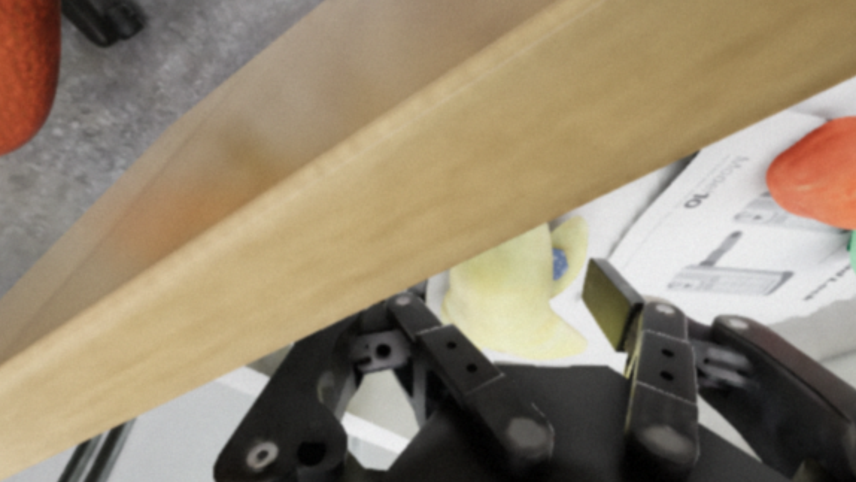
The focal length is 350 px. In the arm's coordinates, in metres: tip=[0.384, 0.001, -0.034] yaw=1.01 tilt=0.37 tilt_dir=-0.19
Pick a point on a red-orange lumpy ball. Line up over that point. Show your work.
Red-orange lumpy ball: at (853, 184)
Spot straight below the gripper: (487, 222)
Offset right in the picture: about 0.147 m
Offset up in the picture: about 0.039 m
Picture right, in the arm's axes = (cos(yaw), sin(yaw)) = (cos(1.01), sin(1.01)) = (0.532, 0.847)
Picture up, in the arm's axes = (-sin(yaw), cos(yaw)) = (-0.847, 0.532)
Move = offset right * picture right + offset up * picture up = 0.147 * (0.532, 0.847) + 0.039 * (-0.847, 0.532) = (0.045, 0.145) m
Target = tip + move = (0.384, 0.001) + (0.045, 0.145) = (0.429, 0.146) m
Distance to move = sqrt(0.045^2 + 0.145^2) = 0.152 m
Lined up before the move (within 0.02 m)? 0.152 >= 0.02, so no
